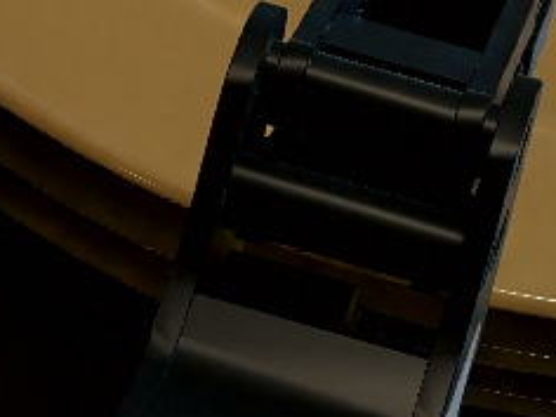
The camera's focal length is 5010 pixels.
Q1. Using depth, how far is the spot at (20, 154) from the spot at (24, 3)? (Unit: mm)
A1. I get 16 millimeters.

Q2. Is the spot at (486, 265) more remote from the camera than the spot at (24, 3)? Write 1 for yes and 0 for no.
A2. 0

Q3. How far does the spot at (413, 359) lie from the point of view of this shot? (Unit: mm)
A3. Approximately 414 millimeters.

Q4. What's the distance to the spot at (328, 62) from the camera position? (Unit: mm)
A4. Roughly 419 millimeters from the viewpoint.

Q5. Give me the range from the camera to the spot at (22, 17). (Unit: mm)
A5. Around 520 millimeters.

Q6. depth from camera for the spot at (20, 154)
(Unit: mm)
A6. Roughly 518 millimeters from the viewpoint.

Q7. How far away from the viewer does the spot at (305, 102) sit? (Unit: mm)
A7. It's 418 millimeters away.

